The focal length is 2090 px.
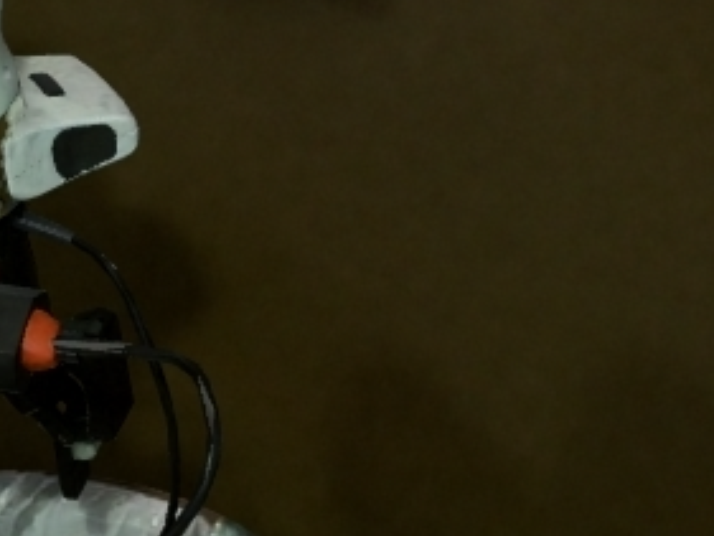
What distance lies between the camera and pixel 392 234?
121.2cm

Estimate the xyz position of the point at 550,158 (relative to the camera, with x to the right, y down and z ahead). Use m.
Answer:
(0.105, -0.059, 1.145)

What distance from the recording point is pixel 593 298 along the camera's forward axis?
3.832ft

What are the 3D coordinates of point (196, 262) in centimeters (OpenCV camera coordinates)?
(-9.9, -0.3, 128.6)

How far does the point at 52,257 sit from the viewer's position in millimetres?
1339

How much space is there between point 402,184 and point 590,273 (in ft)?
0.391

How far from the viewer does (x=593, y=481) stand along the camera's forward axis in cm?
121.8

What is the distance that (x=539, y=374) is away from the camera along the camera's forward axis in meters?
1.205

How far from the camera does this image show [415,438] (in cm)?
126.4

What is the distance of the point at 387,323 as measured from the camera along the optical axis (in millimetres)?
1239

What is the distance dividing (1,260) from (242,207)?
367 millimetres

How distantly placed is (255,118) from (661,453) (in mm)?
303

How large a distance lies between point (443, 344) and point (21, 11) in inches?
12.88

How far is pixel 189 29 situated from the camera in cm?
121.8

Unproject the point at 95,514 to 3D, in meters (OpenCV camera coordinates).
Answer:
(-0.138, 0.130, 1.092)

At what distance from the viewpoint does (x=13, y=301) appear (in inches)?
32.60
